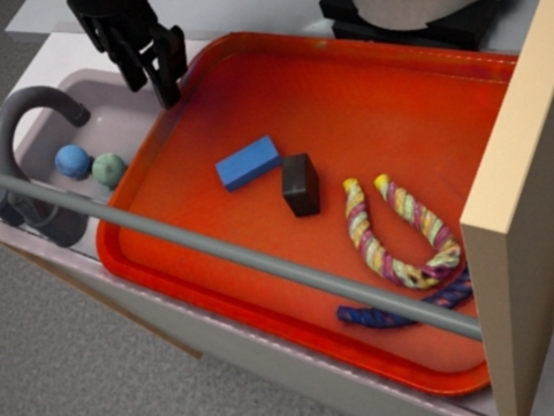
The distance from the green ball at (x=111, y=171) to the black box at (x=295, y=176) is 29.2 centimetres.
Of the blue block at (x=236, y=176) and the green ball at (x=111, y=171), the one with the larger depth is the green ball.
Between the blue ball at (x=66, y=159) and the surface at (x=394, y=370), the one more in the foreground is the surface at (x=394, y=370).
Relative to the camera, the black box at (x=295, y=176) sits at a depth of 51.0 centimetres.
